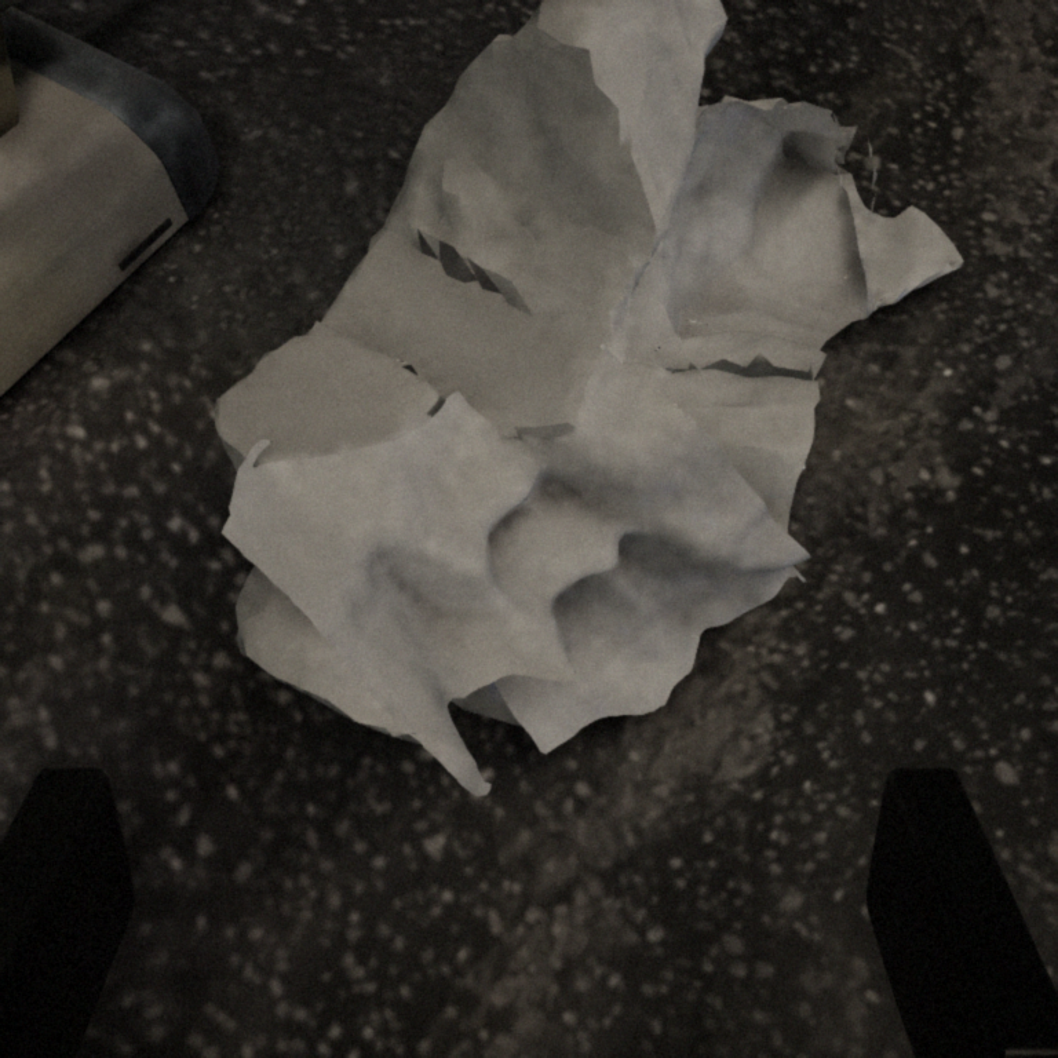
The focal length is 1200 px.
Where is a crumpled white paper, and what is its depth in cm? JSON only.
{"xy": [528, 313], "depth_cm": 17.3}
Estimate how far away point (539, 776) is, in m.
0.195
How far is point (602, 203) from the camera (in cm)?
16.4
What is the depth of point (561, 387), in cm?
16.3
